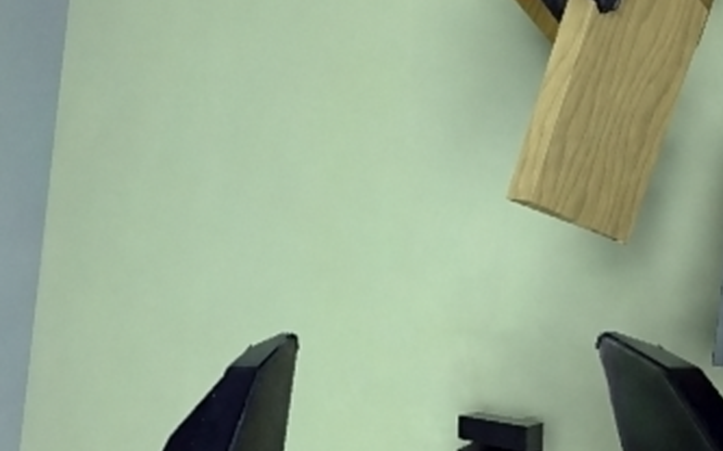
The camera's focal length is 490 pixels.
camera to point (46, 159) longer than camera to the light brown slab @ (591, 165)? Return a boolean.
True
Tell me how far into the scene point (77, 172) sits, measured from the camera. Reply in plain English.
It's 36.4 in away.
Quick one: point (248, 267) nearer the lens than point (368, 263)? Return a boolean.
False
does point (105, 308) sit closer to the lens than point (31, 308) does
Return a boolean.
True
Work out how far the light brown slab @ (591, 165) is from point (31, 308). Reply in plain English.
Around 61.6 in.
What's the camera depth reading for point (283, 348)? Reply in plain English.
About 4.3 in.
